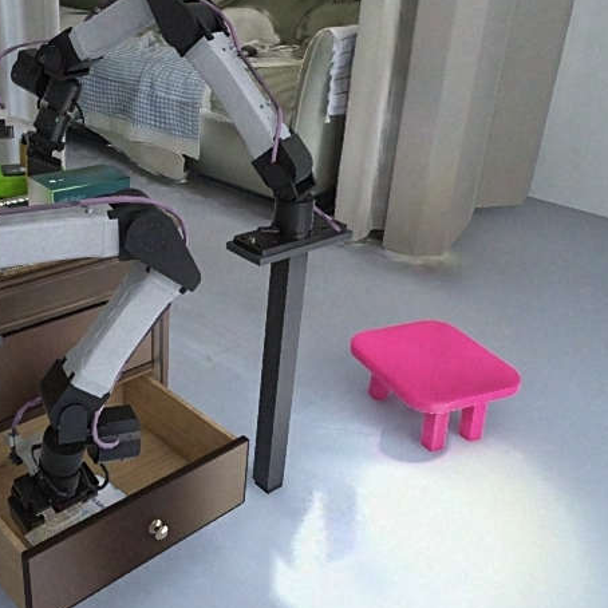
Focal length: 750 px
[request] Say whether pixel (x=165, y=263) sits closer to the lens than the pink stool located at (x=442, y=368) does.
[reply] Yes.
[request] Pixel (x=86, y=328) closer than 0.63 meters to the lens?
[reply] No.
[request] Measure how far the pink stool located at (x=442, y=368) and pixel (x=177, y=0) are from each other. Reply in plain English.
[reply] Straight-line distance, the pink stool located at (x=442, y=368) to pixel (x=177, y=0): 0.912 meters.
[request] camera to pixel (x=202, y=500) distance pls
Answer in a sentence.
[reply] Pixel (x=202, y=500) lies at roughly 1.155 meters from the camera.
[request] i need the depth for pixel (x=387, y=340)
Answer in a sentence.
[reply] The z-distance from the camera to pixel (x=387, y=340) is 1.688 meters.
